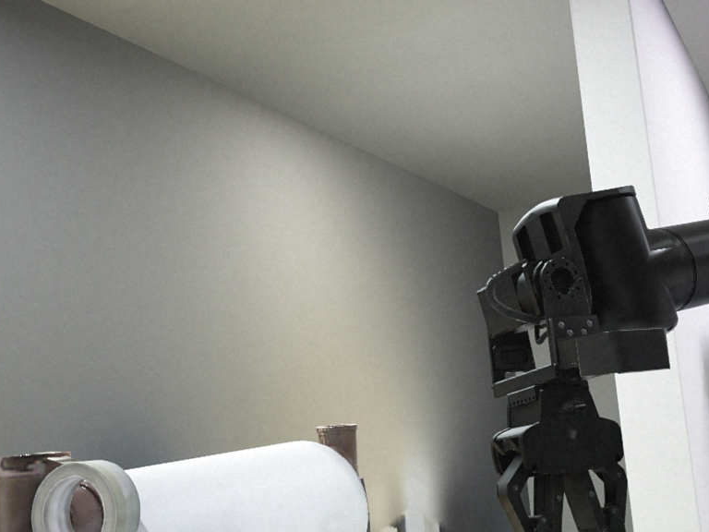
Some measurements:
**Question:** What's the distance from my viewpoint to pixel (573, 288)? Answer in a sentence.
**Answer:** The camera depth at pixel (573, 288) is 652 mm.

**Question:** What's the depth to pixel (538, 328)? Answer in a sentence.
**Answer:** Pixel (538, 328) is at a depth of 686 mm.

**Question:** Tell me the distance from the viewpoint to the clear tape roll at pixel (107, 474). Answer in a sentence.
**Answer:** The camera is separated from the clear tape roll at pixel (107, 474) by 353 mm.

**Question:** Can you tell me which is farther away, pixel (608, 349) or pixel (101, 487)? Answer in a sentence.
**Answer:** Looking at pixel (608, 349) and pixel (101, 487), the one further back is pixel (608, 349).

**Question:** Could you estimate how far pixel (645, 288) is from the camera? Answer in a sentence.
**Answer:** Measured from the camera, pixel (645, 288) is 693 mm away.

**Question:** Estimate, in the real 3D scene, the distance from pixel (134, 500) to the clear tape roll at pixel (107, 474). Answer in a sentence.
**Answer:** The segment joining pixel (134, 500) and the clear tape roll at pixel (107, 474) has a length of 16 mm.

